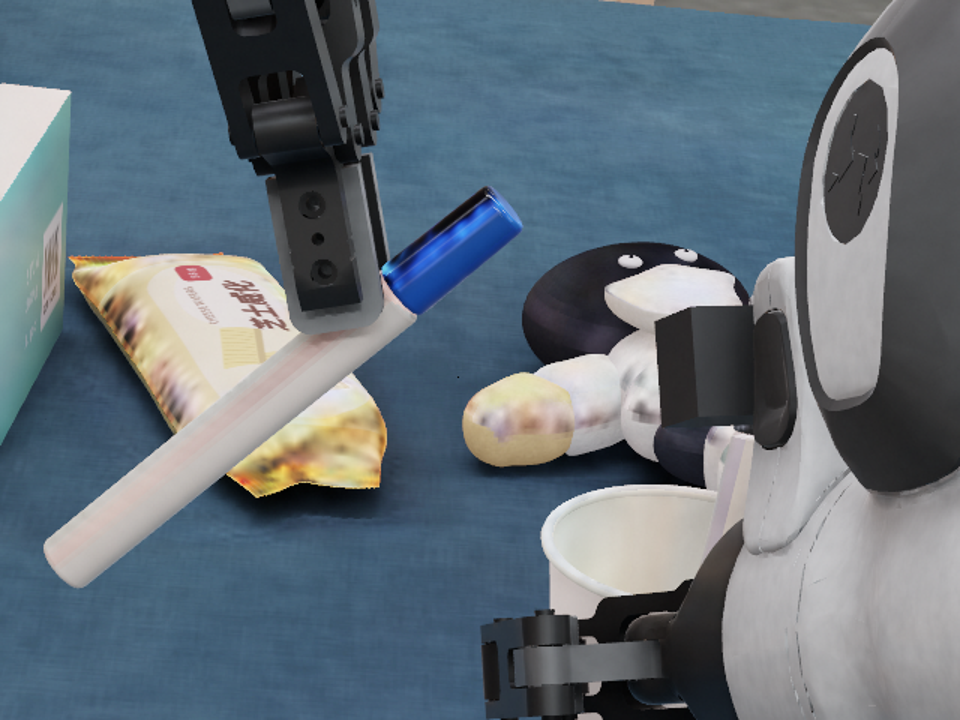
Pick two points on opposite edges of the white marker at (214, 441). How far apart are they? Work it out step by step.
Actual size ≈ 10.8 cm
Edges: (54, 570), (395, 296)
Apparent size = √((395 - 54)² + (570 - 296)²) = 437 px
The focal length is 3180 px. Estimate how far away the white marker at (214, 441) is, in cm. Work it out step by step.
Depth = focal length × actual size / apparent size = 3180 × 10.8 / 437 = 78.6 cm
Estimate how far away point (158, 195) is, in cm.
131.7
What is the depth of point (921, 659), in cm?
60.3
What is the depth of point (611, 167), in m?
1.399
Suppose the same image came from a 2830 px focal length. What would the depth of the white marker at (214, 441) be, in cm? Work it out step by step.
Depth = focal length × actual size / apparent size = 2830 × 10.8 / 437 = 69.9 cm
